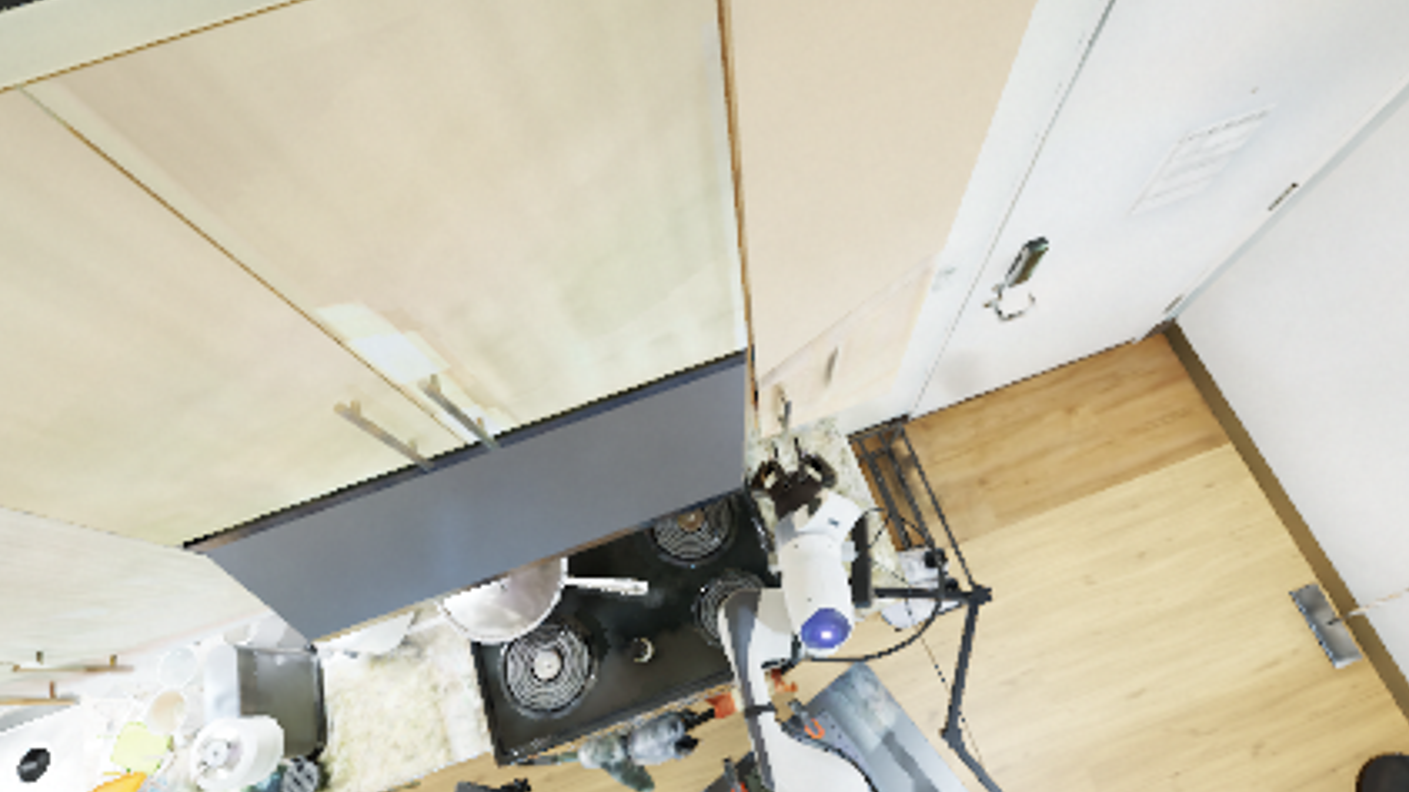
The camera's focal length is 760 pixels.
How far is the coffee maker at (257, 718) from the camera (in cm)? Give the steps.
True size ≈ 27.4 cm
Endpoints: (255, 645), (260, 781)
Size in pixels = √((260 − 255)² + (781 − 645)²) = 136 px
Distance from the camera = focal length × true size / size in pixels = 760 × 27.4 / 136 = 153.1 cm
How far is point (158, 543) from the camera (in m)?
0.926
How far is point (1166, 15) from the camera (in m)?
1.199
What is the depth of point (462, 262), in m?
0.647
